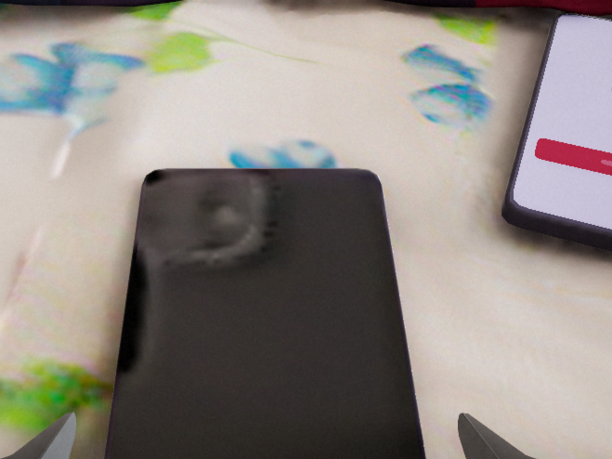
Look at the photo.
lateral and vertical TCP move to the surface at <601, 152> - 131 millimetres right, 52 millimetres up
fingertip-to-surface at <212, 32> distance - 194 millimetres
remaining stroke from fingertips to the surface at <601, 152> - 94 millimetres
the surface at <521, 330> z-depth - 236 millimetres
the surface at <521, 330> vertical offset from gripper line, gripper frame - 3 millimetres up
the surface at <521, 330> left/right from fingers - 86 millimetres right
